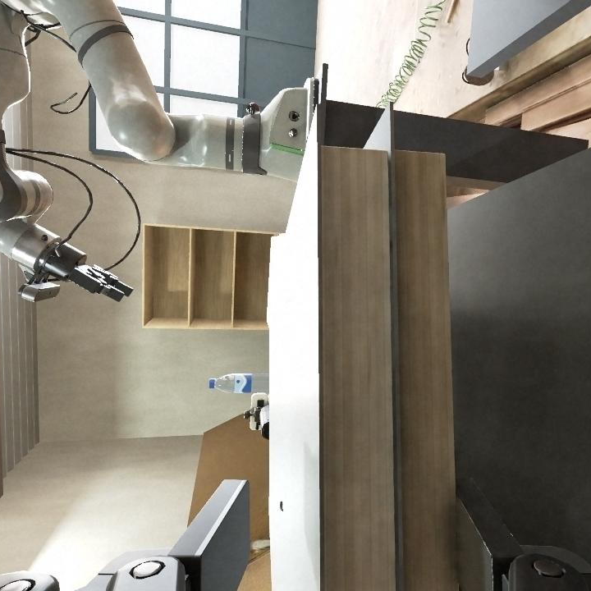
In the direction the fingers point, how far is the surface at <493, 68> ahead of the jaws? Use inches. 6.1 in more.
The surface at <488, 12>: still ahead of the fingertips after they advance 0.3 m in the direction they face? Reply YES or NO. NO
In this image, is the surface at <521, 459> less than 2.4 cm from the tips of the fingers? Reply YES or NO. NO
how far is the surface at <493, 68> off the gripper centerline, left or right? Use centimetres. My estimate is 9.7 cm to the right.
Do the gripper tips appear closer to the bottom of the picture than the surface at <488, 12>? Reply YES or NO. YES.
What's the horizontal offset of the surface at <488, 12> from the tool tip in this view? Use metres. About 0.090 m to the right.
